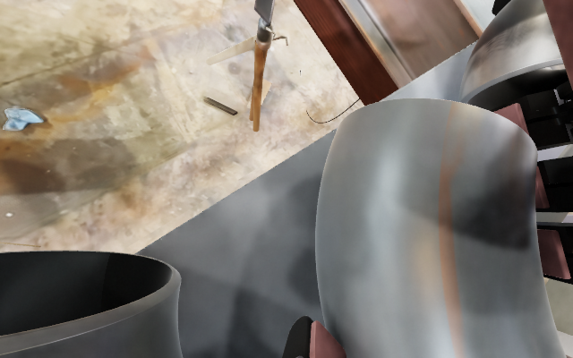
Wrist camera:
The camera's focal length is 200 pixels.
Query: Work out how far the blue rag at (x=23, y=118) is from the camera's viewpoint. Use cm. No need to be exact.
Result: roughly 111 cm
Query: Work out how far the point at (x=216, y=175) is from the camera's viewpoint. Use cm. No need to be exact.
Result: roughly 133 cm
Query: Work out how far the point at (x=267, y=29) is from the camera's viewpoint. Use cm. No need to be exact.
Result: roughly 75 cm
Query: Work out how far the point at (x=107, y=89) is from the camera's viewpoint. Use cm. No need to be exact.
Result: roughly 126 cm
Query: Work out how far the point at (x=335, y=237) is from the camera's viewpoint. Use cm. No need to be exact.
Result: roughly 10 cm
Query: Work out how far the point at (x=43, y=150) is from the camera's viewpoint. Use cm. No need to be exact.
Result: roughly 113 cm
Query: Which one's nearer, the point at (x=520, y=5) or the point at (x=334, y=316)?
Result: the point at (x=334, y=316)
